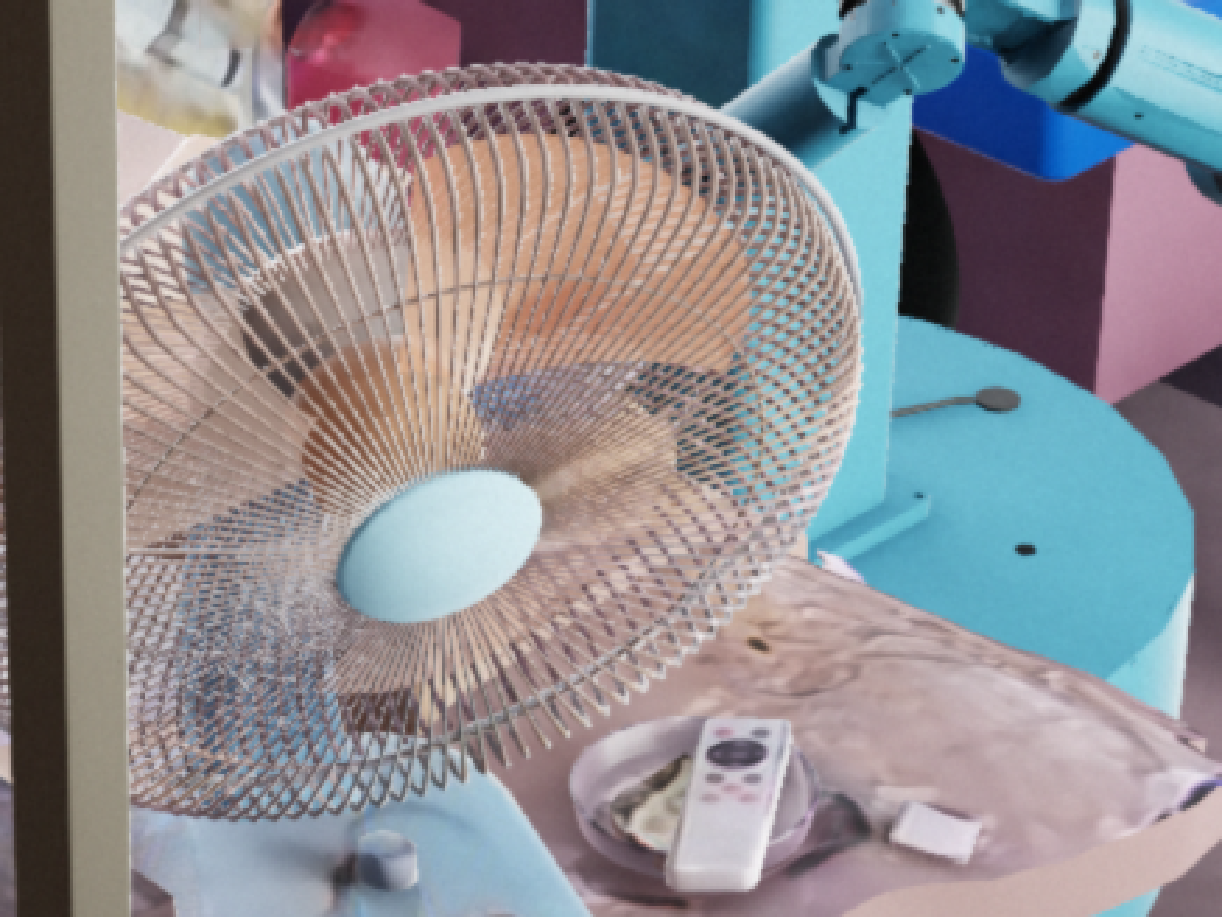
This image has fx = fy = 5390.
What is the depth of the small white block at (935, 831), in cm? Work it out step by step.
True size ≈ 4.0 cm
Endpoints: (895, 821), (975, 841)
Size in pixels = √((975 - 895)² + (841 - 821)²) = 82 px
Distance = focal length × true size / size in pixels = 5390 × 4.0 / 82 = 262.9 cm
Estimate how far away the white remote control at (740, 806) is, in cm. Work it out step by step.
True size ≈ 4.6 cm
Endpoints: (685, 793), (774, 815)
Size in pixels = √((774 - 685)² + (815 - 793)²) = 92 px
Distance = focal length × true size / size in pixels = 5390 × 4.6 / 92 = 269.5 cm
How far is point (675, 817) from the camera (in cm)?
261.9
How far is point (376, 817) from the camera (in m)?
2.541
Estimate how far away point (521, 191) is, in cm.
215.2
